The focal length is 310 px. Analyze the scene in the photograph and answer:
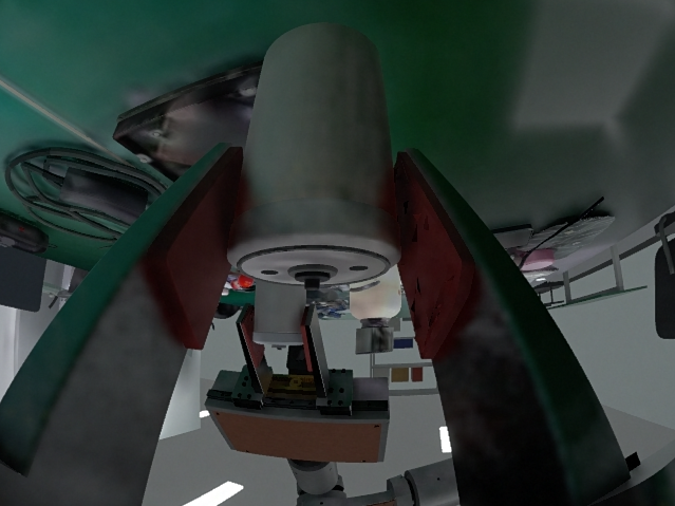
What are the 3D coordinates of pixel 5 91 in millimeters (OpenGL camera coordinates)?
(-202, 98, -89)

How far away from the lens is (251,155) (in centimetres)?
5.8

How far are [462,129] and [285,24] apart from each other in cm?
12.4

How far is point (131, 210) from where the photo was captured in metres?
0.22

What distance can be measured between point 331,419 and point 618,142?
0.31 meters

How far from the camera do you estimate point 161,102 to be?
13.5 cm

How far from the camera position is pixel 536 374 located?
0.075 ft

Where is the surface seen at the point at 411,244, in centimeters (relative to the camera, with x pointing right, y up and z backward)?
(1.4, 0.2, -5.7)

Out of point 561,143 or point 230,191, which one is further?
point 561,143

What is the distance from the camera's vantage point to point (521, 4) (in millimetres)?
83

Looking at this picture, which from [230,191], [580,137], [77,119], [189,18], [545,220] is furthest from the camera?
[545,220]

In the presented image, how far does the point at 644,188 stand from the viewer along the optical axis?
221 millimetres

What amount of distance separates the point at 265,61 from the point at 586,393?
0.299 feet

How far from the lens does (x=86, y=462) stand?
0.02m

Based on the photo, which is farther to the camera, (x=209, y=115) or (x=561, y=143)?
(x=561, y=143)

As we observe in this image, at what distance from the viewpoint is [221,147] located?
0.211 feet

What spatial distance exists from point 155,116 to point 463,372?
0.17m

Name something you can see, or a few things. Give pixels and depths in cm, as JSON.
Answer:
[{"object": "power adapter", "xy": [128, 203], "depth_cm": 21.8}, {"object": "cylinder", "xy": [313, 104], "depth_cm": 5.5}]
